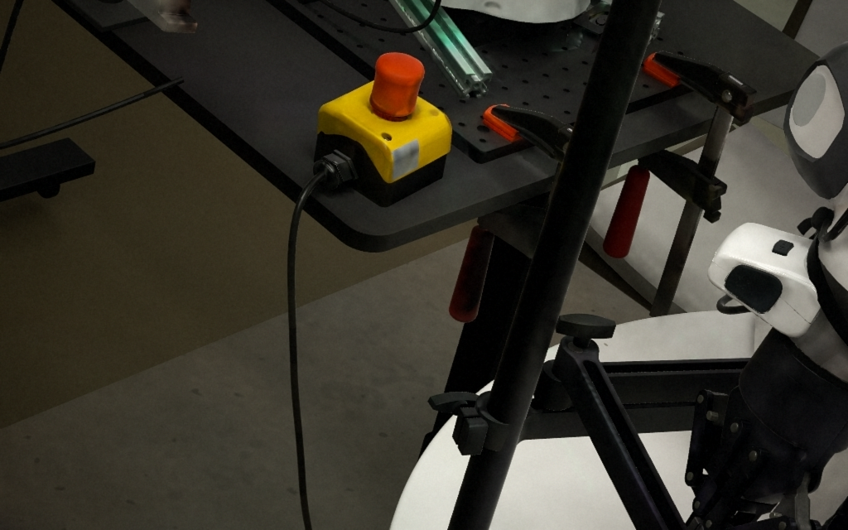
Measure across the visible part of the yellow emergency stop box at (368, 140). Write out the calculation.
Real span ~ 10.8 cm
Opposite edges: (318, 124), (444, 165)
Span in the image = sqrt((444 - 318)**2 + (165 - 124)**2) = 133 px
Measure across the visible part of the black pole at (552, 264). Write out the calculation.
Real span ~ 2.7 cm
Opposite edges: (532, 258), (573, 271)
Span in the image = sqrt((573 - 532)**2 + (271 - 258)**2) = 43 px
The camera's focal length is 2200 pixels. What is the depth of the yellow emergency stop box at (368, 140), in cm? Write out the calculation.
Depth = focal length * real span / span in the image = 2200 * 10.8 / 133 = 178.6 cm
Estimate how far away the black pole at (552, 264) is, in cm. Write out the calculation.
Depth = focal length * real span / span in the image = 2200 * 2.7 / 43 = 138.1 cm
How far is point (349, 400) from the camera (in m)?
2.84
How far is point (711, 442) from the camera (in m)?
1.32
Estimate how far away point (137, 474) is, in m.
2.63
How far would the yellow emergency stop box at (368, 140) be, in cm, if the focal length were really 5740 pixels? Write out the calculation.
Depth = focal length * real span / span in the image = 5740 * 10.8 / 133 = 466.1 cm
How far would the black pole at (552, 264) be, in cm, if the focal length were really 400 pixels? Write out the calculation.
Depth = focal length * real span / span in the image = 400 * 2.7 / 43 = 25.1 cm
